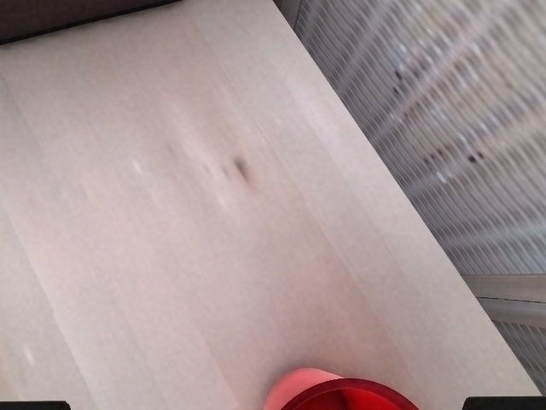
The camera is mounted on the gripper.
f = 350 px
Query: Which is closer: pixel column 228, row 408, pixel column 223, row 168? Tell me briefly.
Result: It looks like pixel column 228, row 408 is nearer.
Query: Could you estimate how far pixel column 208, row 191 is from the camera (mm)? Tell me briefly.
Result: It's about 227 millimetres away.
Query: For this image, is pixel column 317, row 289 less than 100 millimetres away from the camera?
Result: No
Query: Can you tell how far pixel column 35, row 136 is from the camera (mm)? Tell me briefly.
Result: It's 223 millimetres away.
